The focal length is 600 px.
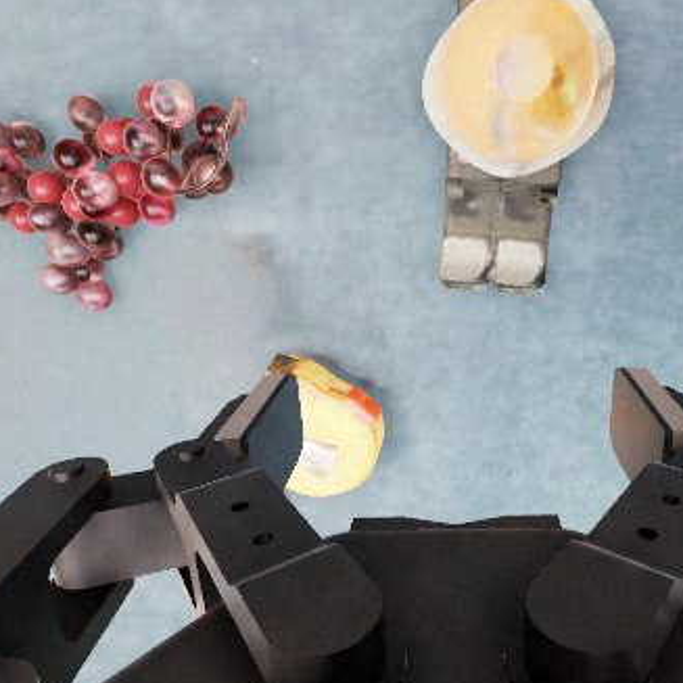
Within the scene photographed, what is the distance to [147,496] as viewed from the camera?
111mm

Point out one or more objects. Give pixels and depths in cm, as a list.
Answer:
- orange jelly cup (542, 57): 21.2 cm

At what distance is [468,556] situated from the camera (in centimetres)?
7.8

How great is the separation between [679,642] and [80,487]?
0.298ft

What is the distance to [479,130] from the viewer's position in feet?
0.774

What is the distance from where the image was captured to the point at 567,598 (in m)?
0.057

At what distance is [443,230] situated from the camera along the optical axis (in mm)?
307

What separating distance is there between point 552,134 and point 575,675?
0.220 meters

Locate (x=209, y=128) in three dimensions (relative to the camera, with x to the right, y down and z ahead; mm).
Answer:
(-58, -101, 301)

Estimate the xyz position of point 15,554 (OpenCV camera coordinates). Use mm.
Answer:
(-42, 29, 91)

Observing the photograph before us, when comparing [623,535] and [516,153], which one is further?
[516,153]

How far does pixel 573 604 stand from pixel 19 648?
7.3 cm

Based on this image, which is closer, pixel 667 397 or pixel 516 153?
pixel 667 397

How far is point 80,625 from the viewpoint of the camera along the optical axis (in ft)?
0.341

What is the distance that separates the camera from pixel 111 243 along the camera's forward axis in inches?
13.07

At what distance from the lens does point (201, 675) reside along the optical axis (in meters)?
0.067

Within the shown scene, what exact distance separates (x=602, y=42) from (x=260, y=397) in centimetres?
22.7

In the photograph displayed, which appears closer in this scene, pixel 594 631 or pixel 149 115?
pixel 594 631
